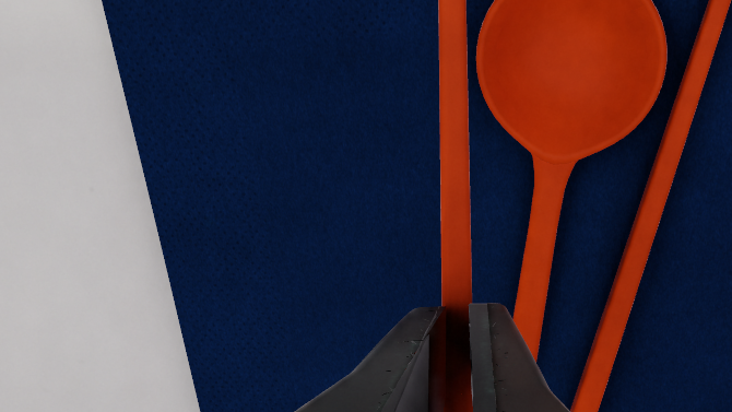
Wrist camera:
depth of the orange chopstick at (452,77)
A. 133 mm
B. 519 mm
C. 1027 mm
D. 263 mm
A.

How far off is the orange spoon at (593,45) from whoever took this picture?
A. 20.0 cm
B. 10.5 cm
A.

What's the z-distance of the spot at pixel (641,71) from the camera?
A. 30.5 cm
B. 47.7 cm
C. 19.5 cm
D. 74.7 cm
C.

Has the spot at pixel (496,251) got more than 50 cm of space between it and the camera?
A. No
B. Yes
A.

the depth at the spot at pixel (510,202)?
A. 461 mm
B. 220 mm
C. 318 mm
B.

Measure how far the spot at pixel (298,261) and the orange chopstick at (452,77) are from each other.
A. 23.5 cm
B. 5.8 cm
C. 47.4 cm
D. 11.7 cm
D.

